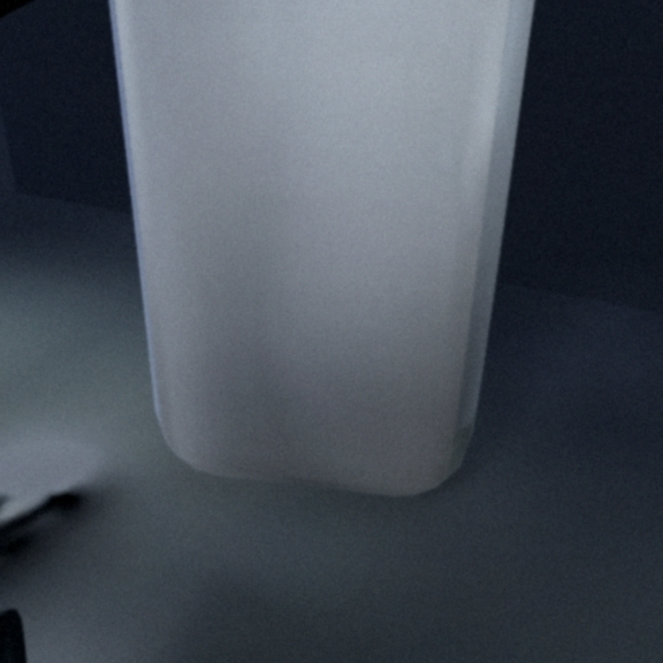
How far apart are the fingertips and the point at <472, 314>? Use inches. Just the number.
3.2

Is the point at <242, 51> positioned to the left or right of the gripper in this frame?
left

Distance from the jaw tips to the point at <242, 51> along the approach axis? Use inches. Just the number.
1.8

